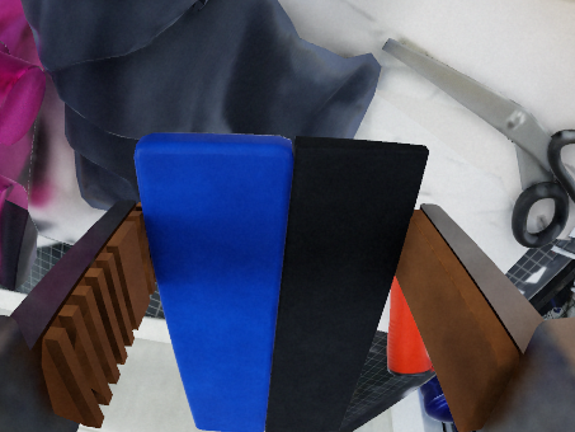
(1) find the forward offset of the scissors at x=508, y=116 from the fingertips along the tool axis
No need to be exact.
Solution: The scissors at x=508, y=116: 5 inches.
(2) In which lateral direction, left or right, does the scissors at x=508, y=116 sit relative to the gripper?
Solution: Right, I think.
